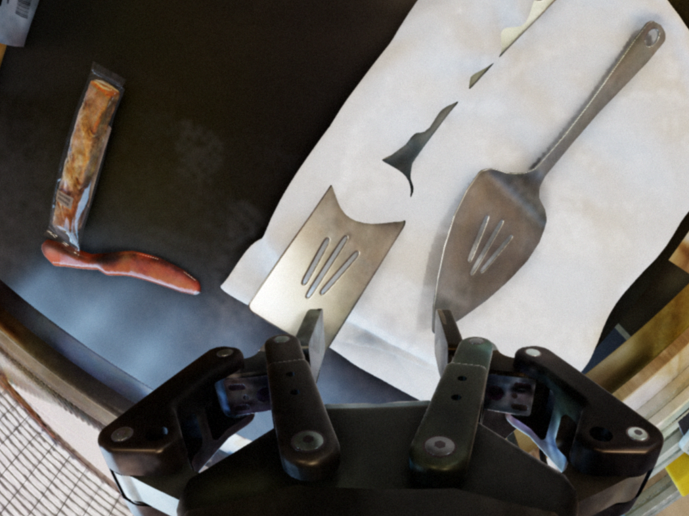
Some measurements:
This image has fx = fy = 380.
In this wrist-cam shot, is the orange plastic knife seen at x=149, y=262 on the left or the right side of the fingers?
Confirmed: left.
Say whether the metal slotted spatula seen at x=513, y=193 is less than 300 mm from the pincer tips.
yes
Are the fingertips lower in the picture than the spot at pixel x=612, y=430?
No.
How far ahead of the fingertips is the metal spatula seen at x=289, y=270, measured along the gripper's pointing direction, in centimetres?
5.0 cm forward.
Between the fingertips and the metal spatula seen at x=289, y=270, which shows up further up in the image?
In the image, the metal spatula seen at x=289, y=270 appears further up.
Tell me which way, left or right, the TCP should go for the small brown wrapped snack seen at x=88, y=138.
Left!
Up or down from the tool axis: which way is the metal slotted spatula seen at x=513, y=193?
The gripper should go up.
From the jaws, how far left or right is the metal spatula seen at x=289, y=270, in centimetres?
Around 5.2 cm left.
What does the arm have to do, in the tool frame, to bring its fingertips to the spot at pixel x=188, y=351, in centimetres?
It's 17.1 cm left, 7.4 cm down and 11.7 cm forward in the gripper's frame.
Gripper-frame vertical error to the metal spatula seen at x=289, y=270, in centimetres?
It's 1.5 cm up.
